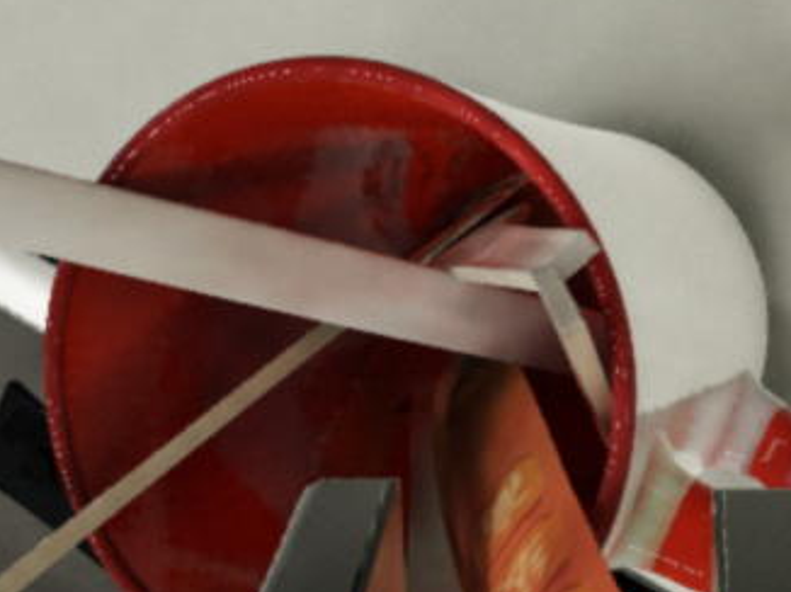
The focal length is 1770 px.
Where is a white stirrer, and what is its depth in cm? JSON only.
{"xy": [8, 219], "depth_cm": 23.9}
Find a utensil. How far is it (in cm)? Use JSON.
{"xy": [571, 326], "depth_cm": 19.6}
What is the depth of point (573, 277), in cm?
34.4
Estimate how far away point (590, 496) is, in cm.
34.5
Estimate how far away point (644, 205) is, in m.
0.273
